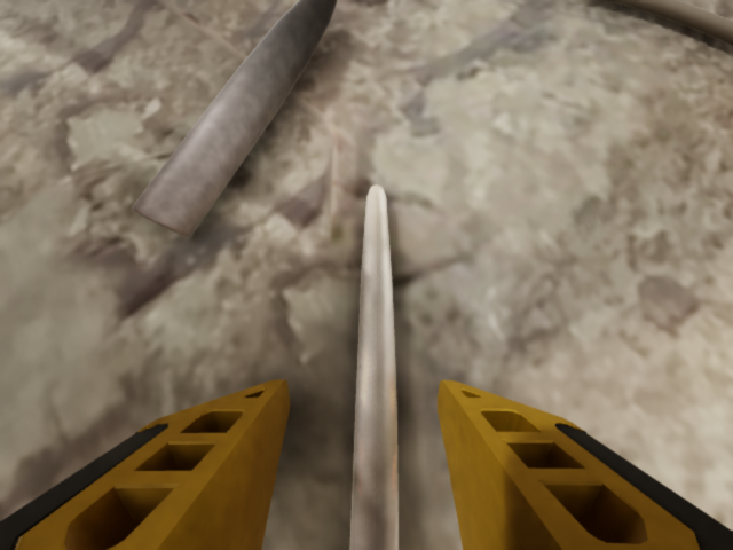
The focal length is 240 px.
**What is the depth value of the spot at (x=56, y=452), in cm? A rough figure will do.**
about 10 centimetres

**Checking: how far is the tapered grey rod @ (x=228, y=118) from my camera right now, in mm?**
about 104 millimetres

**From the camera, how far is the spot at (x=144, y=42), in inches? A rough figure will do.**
about 6 inches

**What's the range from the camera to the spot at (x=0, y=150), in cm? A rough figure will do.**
about 13 centimetres

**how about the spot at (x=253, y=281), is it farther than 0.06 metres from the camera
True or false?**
true

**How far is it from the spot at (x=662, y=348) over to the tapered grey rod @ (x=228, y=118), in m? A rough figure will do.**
about 0.21 metres

